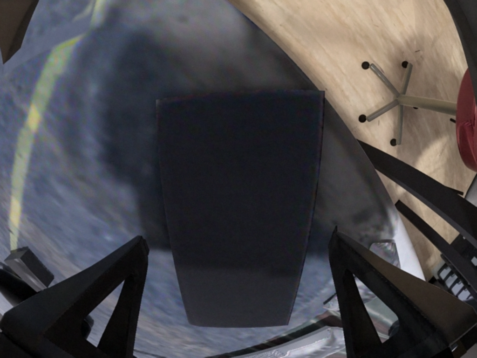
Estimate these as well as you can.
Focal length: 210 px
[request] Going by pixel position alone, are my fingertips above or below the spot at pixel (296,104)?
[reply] below
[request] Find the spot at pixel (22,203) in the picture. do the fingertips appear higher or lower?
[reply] lower
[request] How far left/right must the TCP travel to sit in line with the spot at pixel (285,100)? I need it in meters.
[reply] right 0.016 m
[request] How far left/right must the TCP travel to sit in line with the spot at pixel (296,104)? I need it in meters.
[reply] right 0.020 m
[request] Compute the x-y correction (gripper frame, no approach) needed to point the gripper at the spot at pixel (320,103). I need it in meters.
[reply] right 0.029 m; up 0.065 m
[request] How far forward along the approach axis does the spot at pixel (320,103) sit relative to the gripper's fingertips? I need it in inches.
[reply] 0.2 in
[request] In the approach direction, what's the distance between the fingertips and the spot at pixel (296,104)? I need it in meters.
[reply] 0.005 m
